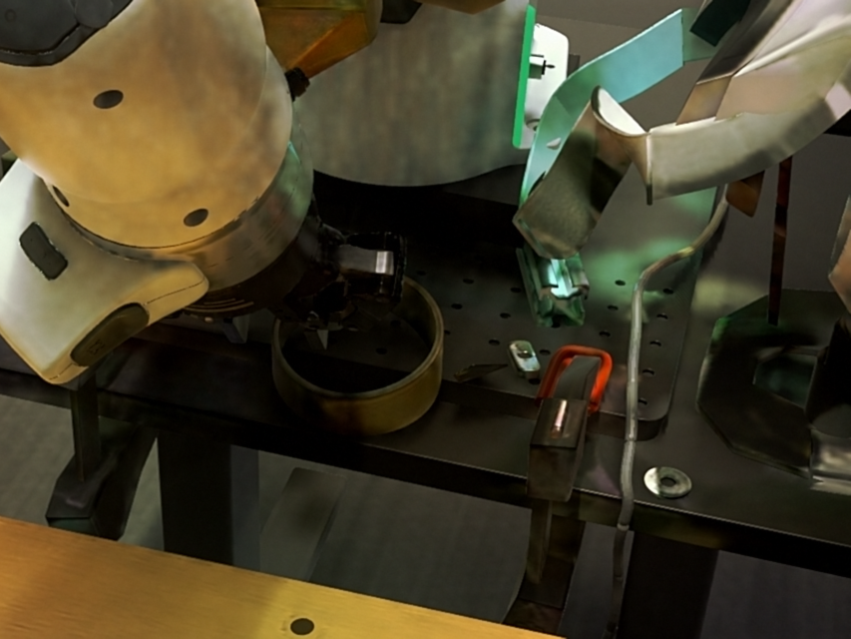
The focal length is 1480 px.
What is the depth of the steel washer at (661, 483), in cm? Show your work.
Real span: about 2.1 cm
Opposite edges: (644, 483), (691, 483)
Span in the image = 691 - 644 = 47 px
Depth = focal length * real span / span in the image = 1480 * 2.1 / 47 = 66.1 cm
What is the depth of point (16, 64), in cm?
37.9
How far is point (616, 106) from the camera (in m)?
0.681
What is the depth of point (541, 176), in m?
0.783
